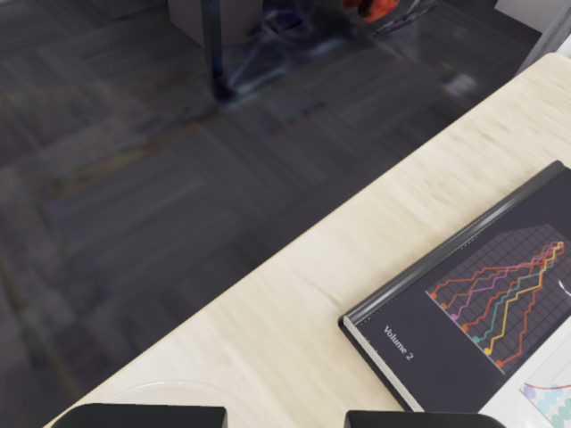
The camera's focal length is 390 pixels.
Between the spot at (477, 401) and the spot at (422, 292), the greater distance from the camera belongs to the spot at (422, 292).
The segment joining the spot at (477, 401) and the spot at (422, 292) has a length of 8 cm.
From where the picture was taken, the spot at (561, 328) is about 28 cm away.
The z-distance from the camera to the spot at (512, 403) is 25 cm.
